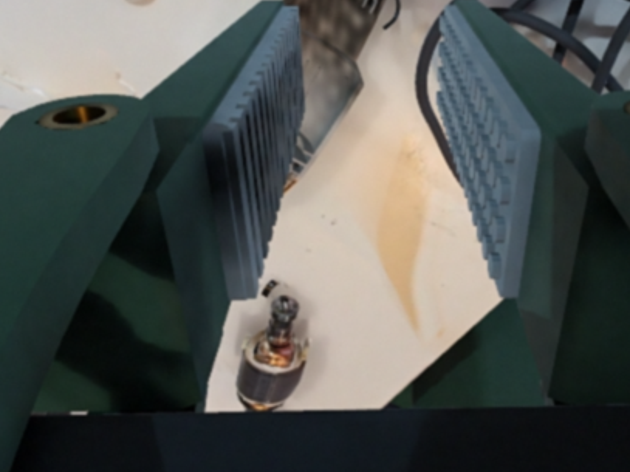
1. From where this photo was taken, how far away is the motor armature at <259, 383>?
37.9 cm.
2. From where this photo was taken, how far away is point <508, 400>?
67.8 cm.
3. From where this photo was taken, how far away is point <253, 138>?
7.0 cm.
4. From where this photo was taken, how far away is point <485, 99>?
6.9 cm.
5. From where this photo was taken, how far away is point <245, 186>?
6.6 cm.
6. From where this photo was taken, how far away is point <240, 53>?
8.2 cm.
